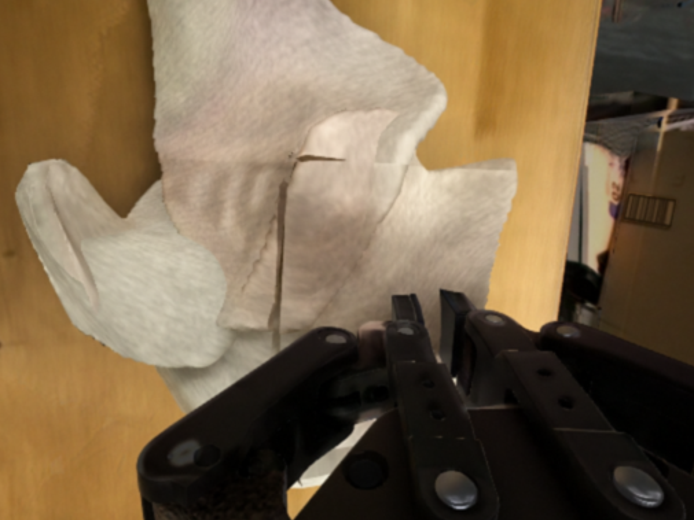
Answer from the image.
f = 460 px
Query: how far away is the surface at (693, 343) from the camera in this shot
[millimeters] Tell me briefly.
Result: Somewhere near 603 mm.
Query: For this image, determine the depth of the surface at (495, 287). [millimeters] Answer in a sentence.
Result: I'd estimate 267 mm.
Query: Pick the farther one: the surface at (355, 183) or the surface at (612, 380). Answer in a sentence.
Result: The surface at (355, 183) is further away.
Query: Does the surface at (355, 205) sit beyond the 60 mm mark from the camera?
Result: yes
